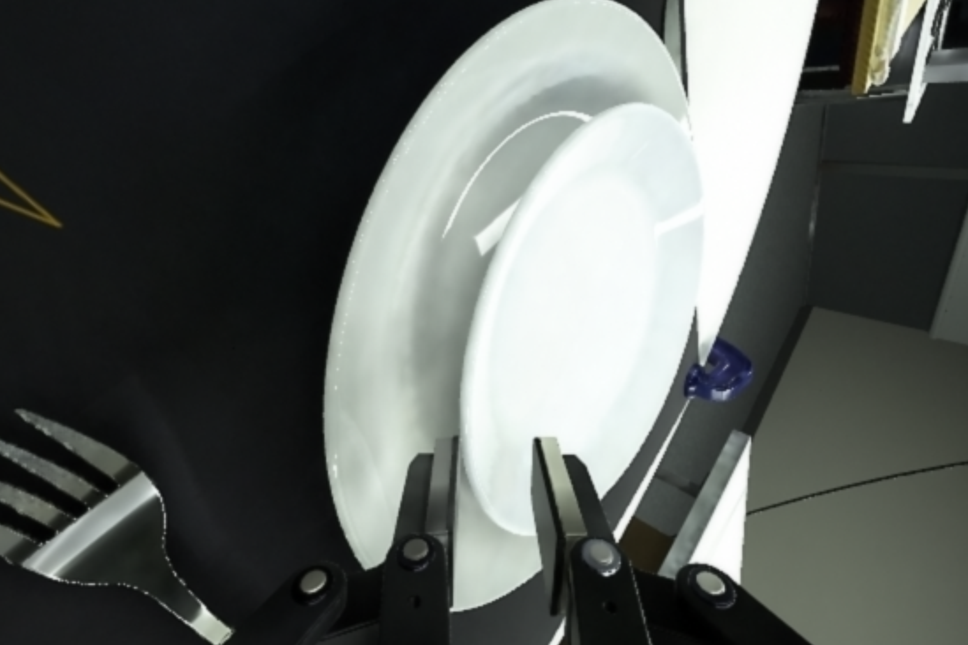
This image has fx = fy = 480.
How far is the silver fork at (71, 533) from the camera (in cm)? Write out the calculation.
Physical size ≈ 3.2 cm
Opposite edges: (49, 579), (114, 449)
Size in pixels = √((114 − 49)² + (579 − 449)²) = 145 px
Distance = focal length × physical size / size in pixels = 480 × 3.2 / 145 = 10.6 cm
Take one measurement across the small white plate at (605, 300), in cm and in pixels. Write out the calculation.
Physical size ≈ 18.0 cm
Opposite edges: (511, 531), (653, 105)
Size in pixels = √((653 − 511)² + (531 − 105)²) = 449 px
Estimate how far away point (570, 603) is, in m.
0.095
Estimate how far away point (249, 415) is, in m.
0.133
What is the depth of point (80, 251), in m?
0.100
